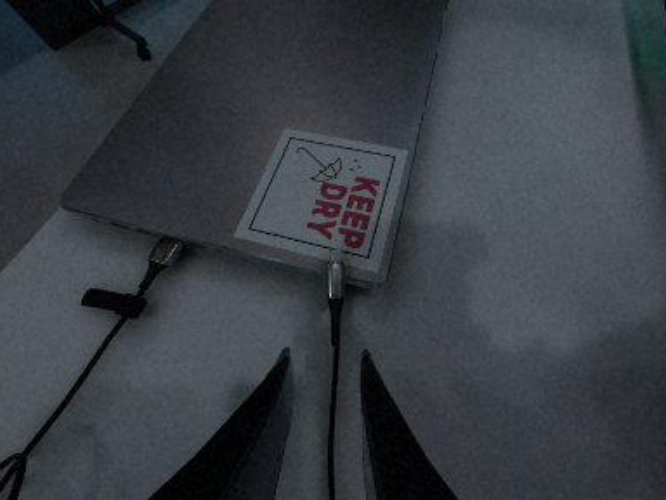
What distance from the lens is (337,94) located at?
0.213 m

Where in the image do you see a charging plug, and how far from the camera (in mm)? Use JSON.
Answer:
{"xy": [333, 273], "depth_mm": 149}

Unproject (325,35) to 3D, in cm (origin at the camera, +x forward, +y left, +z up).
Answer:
(24.2, 0.6, 18.7)

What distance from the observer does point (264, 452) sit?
0.074m

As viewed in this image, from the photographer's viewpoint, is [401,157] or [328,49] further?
[328,49]

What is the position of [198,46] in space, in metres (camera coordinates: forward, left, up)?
(0.251, 0.118, 0.181)

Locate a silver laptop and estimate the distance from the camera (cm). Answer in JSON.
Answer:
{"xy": [191, 162], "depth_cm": 19.8}

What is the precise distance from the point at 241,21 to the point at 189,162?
0.536 ft

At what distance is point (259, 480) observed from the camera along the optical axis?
0.071 m

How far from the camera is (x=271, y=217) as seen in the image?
0.174 meters

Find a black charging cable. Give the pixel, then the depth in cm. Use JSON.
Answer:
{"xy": [130, 304], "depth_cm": 16.8}

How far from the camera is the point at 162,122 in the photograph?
216 millimetres

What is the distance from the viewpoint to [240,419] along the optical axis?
0.075m

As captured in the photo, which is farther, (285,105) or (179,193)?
(285,105)

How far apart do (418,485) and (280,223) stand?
0.142 m

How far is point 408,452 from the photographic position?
0.062m

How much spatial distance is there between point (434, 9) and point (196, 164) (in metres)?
0.247

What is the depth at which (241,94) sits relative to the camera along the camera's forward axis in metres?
0.221

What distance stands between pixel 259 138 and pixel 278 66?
7.7 centimetres

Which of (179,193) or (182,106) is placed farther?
(182,106)
